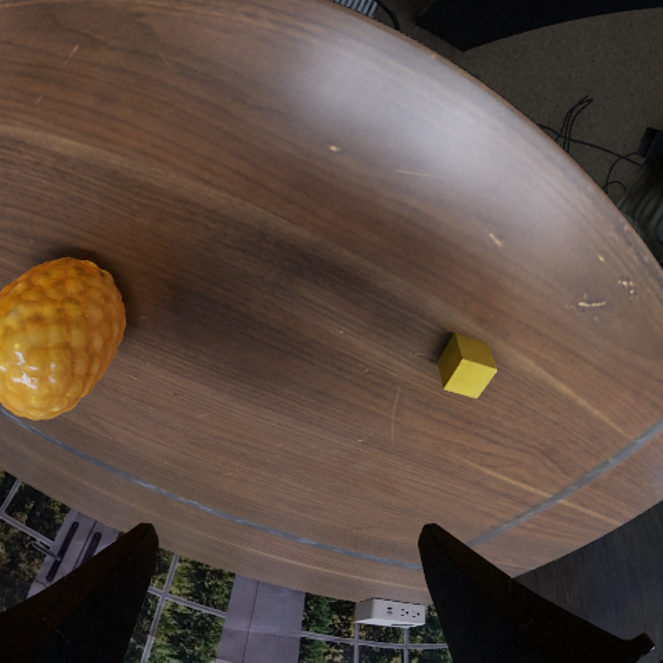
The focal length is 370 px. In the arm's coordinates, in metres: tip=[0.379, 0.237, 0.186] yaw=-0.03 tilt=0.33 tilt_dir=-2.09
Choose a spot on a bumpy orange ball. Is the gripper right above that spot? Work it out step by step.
Bumpy orange ball: pixel (18, 331)
Spot straight below the gripper: (326, 303)
Gap right in the image ≈ -0.143 m
Gap up in the image ≈ 0.028 m, after correcting for the viewing angle (in raw pixels, the point is below the landing spot)
Image right, in the arm's axes = (cos(yaw), sin(yaw)) = (cos(-0.03), sin(-0.03)) = (1.000, -0.030)
Image up, in the arm's axes = (-sin(yaw), cos(yaw)) = (0.030, 1.000)
Move = gap right × image right + gap up × image up = -0.143 × (1.000, -0.030) + 0.028 × (0.030, 1.000) = (-0.142, 0.032) m
Goal = tip + move = (0.379, 0.237) + (-0.142, 0.032) = (0.237, 0.269) m
Distance to move = √((-0.142)² + 0.032²) = 0.146 m
Lined up (within 0.02 m)? 0.146 ≥ 0.02, so no
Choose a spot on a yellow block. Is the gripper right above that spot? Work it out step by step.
Yellow block: pixel (460, 371)
Spot straight below the gripper: (326, 303)
Gap right in the image ≈ 0.079 m
Gap up in the image ≈ -0.018 m
Image right, in the arm's axes = (cos(yaw), sin(yaw)) = (cos(-0.03), sin(-0.03)) = (1.000, -0.030)
Image up, in the arm's axes = (-sin(yaw), cos(yaw)) = (0.030, 1.000)
Move = gap right × image right + gap up × image up = 0.079 × (1.000, -0.030) + (-0.018) × (0.030, 1.000) = (0.078, -0.020) m
Goal = tip + move = (0.379, 0.237) + (0.078, -0.020) = (0.457, 0.217) m
Distance to move = √(0.078² + (-0.020)²) = 0.081 m
Lined up (within 0.02 m)? 0.081 ≥ 0.02, so no
